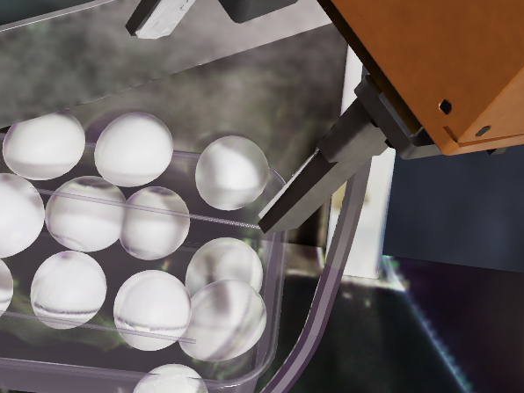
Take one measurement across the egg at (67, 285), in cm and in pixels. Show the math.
Real size ≈ 4.0 cm
Endpoints: (33, 280), (106, 291)
Size in the image = √((106 - 33)² + (291 - 280)²) = 74 px
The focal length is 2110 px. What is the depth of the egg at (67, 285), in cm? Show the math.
Distance = focal length · real size / size in the image = 2110 · 4.0 / 74 = 114.1 cm
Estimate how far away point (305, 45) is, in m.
1.14
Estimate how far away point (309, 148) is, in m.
1.20
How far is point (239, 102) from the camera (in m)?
1.18
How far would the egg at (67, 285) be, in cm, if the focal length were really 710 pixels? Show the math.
Distance = focal length · real size / size in the image = 710 · 4.0 / 74 = 38.4 cm
